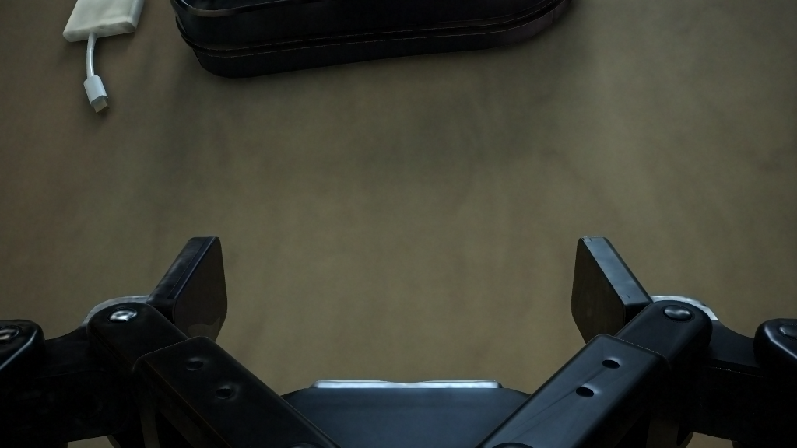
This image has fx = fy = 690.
Wrist-cam up/down from the tool axis toward the white adapter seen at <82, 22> = up
pixel <500, 345> offset above or below gripper aim (wrist camera) = down: 6.7 centimeters
pixel <366, 85> vert. offset from the gripper axis, wrist cam = up: 0.8 centimeters
